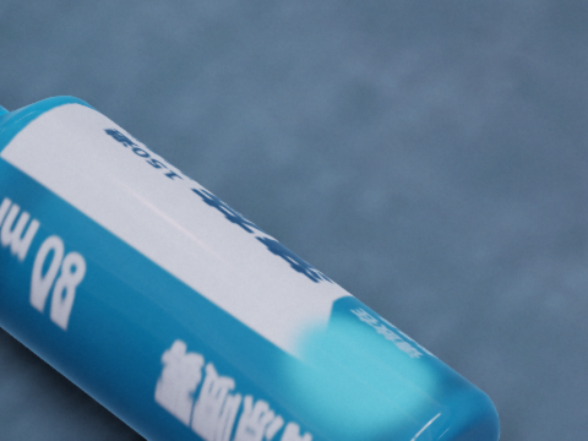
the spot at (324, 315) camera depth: 51.8 centimetres.
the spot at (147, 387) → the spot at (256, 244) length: 3.3 centimetres.
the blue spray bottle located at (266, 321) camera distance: 51.5 centimetres.
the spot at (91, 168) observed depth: 53.4 centimetres.
